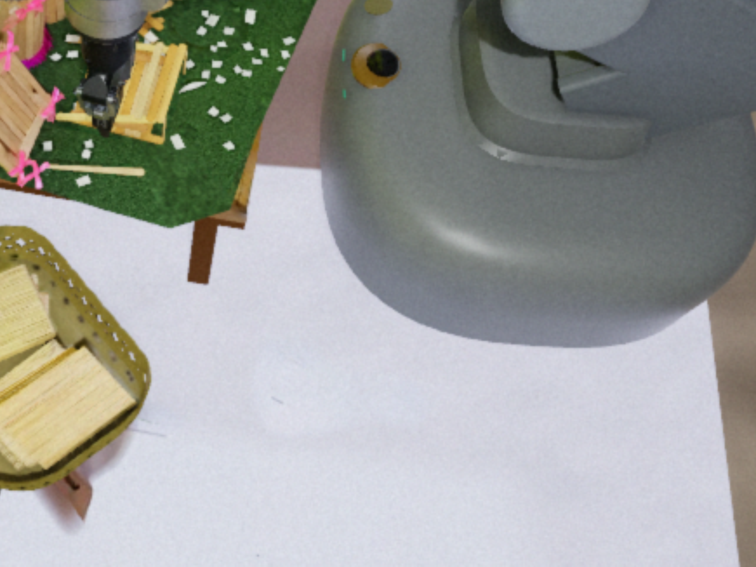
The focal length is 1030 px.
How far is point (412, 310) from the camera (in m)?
1.326
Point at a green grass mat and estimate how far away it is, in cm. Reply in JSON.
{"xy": [179, 183], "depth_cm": 112.4}
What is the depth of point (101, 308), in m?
1.081
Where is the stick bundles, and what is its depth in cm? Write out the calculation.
Position in the image: (58, 420)
Opposite edges: (6, 446), (109, 372)
Apparent size = √((109 − 6)² + (446 − 372)²) = 127 px
Physical size ≈ 12.5 cm
Depth = focal length × physical size / apparent size = 1030 × 12.5 / 127 = 101.4 cm
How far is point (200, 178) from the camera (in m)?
1.130
